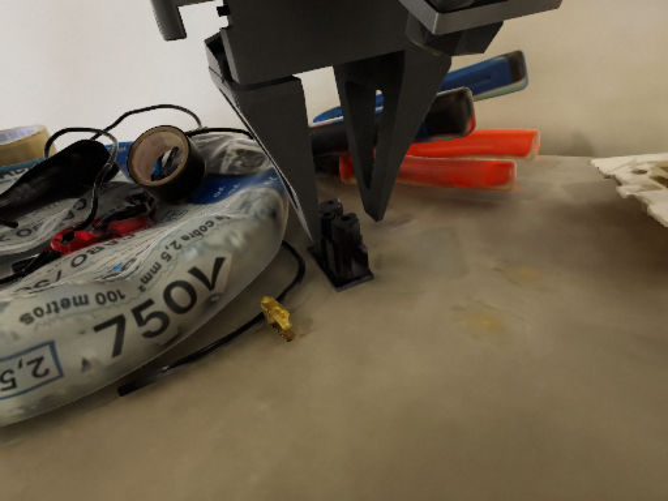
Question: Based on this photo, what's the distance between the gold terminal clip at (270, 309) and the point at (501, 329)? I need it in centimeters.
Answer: 8.4

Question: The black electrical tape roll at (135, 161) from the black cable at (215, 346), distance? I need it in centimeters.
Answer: 14.4

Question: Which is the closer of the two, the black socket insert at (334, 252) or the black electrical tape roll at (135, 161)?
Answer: black socket insert

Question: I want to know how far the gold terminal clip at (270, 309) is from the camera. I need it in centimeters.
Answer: 15.6

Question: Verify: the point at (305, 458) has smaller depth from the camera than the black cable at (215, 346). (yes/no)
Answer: Yes

